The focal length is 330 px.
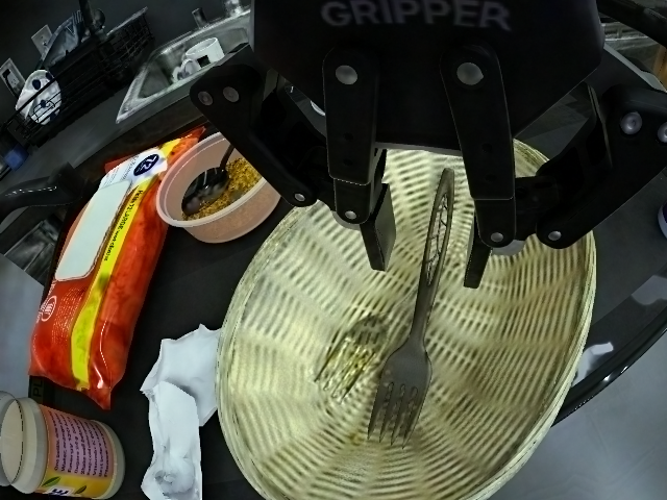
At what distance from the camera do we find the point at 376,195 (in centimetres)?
12.1

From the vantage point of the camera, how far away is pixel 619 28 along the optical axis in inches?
17.87

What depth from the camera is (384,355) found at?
17.5cm

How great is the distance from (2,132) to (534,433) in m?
1.03

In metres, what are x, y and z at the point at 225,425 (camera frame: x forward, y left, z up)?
(0.123, 0.047, -0.076)

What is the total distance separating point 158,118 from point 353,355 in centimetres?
41.5

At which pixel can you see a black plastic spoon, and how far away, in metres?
[199, 190], 0.276 metres

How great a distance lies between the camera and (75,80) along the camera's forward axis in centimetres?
48.1

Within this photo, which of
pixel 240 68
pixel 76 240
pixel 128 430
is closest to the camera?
pixel 240 68

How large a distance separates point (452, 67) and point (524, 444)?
0.12 meters

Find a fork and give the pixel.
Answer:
[404, 371]

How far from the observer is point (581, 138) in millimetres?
74

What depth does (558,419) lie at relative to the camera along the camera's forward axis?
12.7cm

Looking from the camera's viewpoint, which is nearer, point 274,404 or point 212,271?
point 274,404

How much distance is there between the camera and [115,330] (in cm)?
18.9

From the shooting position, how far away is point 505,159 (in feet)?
0.21

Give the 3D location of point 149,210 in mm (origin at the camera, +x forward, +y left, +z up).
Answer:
(247, 156, 33)

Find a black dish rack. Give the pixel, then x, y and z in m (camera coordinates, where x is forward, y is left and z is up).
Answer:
(81, 82), at (0.501, 0.549, 0.365)

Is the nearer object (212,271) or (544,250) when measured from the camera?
(544,250)

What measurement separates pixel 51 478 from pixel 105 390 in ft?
0.24
